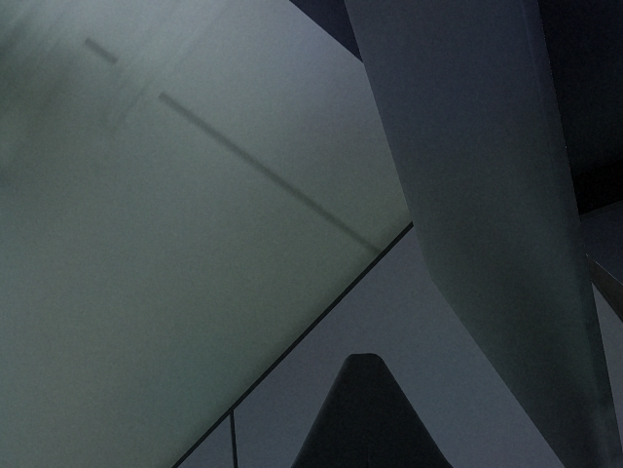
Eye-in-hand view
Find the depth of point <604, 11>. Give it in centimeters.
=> 23.4 centimeters
